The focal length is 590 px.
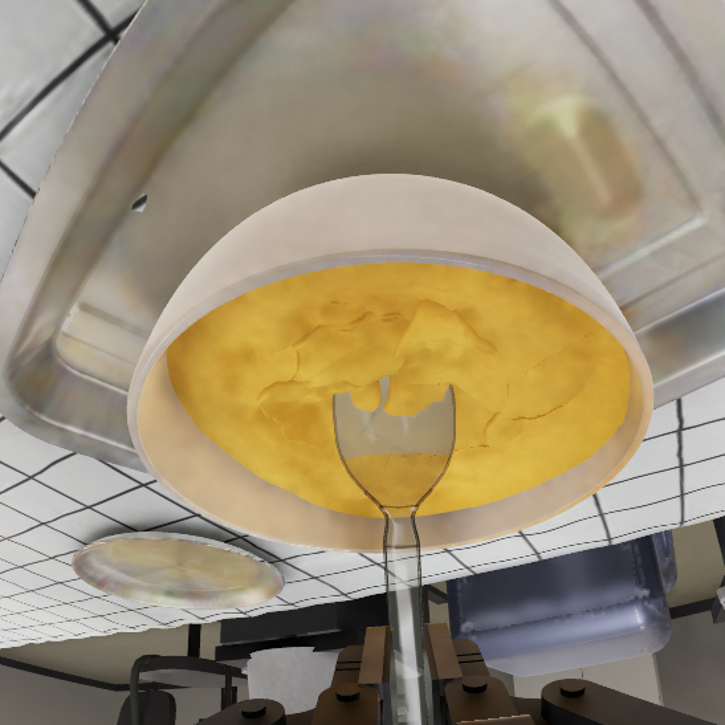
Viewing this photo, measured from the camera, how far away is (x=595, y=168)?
0.417 feet

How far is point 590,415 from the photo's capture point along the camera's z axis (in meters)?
0.133

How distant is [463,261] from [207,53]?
66mm

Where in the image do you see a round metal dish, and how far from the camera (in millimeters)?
(210, 573), 350 millimeters

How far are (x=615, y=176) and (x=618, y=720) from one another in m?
0.119

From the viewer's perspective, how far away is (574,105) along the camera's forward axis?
11.6 cm

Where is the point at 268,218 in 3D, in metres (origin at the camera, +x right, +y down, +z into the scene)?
(-0.017, -0.026, 0.101)

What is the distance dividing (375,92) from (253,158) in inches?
1.24

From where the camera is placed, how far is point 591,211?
138 millimetres

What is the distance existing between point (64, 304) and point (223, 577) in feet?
0.827

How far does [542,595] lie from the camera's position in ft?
1.529

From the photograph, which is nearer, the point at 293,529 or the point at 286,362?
the point at 286,362

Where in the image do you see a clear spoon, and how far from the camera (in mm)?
[389,461], 144 mm

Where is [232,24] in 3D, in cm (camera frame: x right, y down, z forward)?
(-2.5, -6.4, 9.7)

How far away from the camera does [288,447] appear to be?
0.489 feet

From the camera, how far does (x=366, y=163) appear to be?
132 mm

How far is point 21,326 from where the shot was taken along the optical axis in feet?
0.481

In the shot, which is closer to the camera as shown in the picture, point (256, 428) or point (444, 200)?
point (444, 200)
